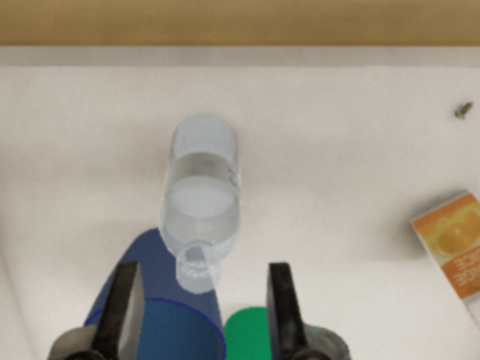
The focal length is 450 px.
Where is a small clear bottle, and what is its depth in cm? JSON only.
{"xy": [207, 140], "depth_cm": 21.9}
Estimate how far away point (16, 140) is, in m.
0.259
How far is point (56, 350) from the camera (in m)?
0.120
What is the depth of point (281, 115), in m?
0.253
